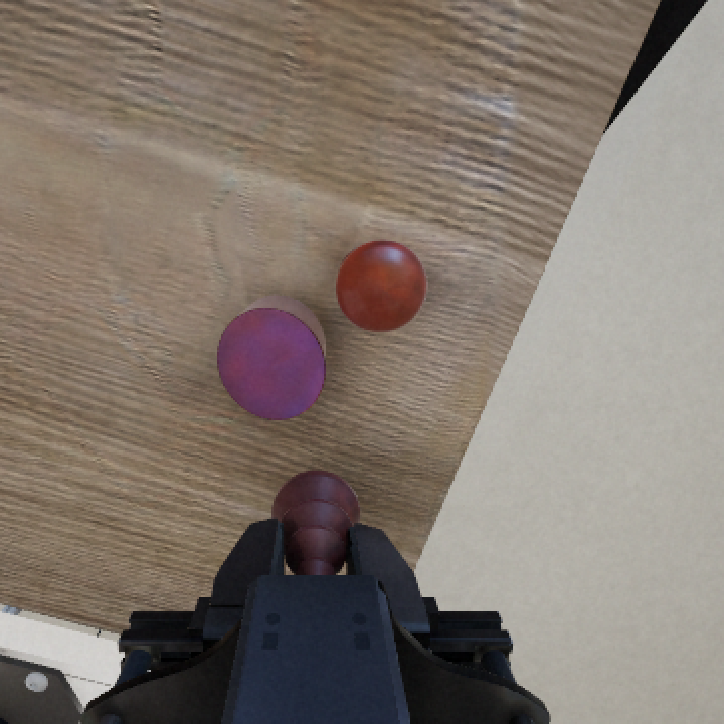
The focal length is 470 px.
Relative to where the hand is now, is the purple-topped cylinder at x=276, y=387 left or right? Left.
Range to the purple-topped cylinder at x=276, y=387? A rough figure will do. 17 cm.
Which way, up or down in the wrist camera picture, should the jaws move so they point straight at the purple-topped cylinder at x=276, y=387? Up.
